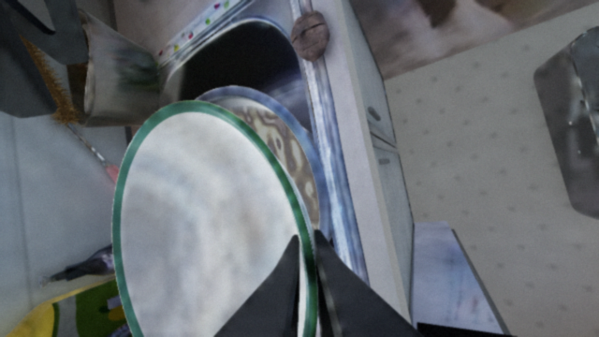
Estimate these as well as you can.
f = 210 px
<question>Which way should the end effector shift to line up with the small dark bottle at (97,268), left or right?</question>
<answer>left</answer>
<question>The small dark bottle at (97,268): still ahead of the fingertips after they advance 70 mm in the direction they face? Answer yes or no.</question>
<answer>yes</answer>
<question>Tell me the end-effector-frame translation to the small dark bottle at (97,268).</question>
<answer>329 mm to the left, 207 mm down, 154 mm forward</answer>
